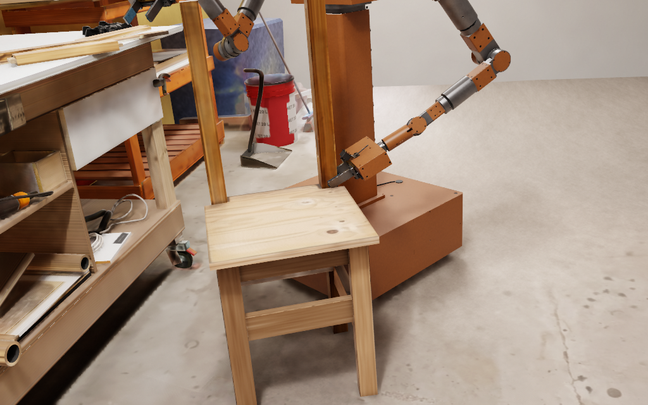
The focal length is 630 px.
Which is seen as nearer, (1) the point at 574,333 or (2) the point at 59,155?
(2) the point at 59,155

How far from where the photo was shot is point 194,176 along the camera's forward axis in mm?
3356

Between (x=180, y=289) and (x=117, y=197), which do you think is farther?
(x=117, y=197)

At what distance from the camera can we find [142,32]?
203.7 cm

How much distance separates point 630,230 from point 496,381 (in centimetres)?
106.5

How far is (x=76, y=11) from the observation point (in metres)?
2.592

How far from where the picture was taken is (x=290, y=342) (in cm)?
188.4

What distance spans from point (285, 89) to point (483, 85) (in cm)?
197.8

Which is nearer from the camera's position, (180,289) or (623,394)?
(623,394)

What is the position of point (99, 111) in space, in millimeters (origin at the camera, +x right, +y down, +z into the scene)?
(-645, -261, 1809)

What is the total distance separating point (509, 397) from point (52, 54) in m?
1.438

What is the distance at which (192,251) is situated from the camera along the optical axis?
2.342 m

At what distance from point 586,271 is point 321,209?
104.7 cm

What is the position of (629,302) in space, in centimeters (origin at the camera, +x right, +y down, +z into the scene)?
(92.9, 30.5, 191.4)

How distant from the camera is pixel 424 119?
1746 mm

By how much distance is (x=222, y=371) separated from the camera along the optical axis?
1779 mm

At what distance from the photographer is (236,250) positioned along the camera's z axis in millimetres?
1408
